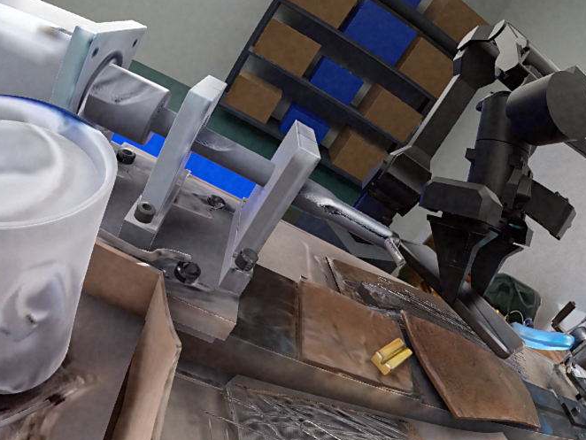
Operator: How long would a straight line from the brown board at (474, 383) to pixel (256, 366) be? Tell me briefly.
Robot: Close to 24.3 cm.
Operator: How far does the camera sit from pixel (61, 357)? Tell me briefly.
Robot: 15.1 cm from the camera.
Operator: At what distance from the camera does the brown board at (474, 383) appear? Answer in a sentence.
Robot: I'd say 35.3 cm.
Operator: Estimate how far from the lens pixel (15, 242) is. Answer in a sentence.
Robot: The depth is 8.6 cm.
Operator: Depth of pixel (80, 306) from the viewer? Tell me briefly.
Robot: 19.7 cm or so.
Operator: What's the depth of pixel (275, 309) in this frame? Answer in a sentence.
Robot: That's 30.5 cm.
Operator: How far back from the lens is pixel (256, 366)? Answer in a sentence.
Robot: Its depth is about 27.2 cm.
Operator: the depth at pixel (224, 252)? Answer in a sentence.
Robot: I'd estimate 27.4 cm.
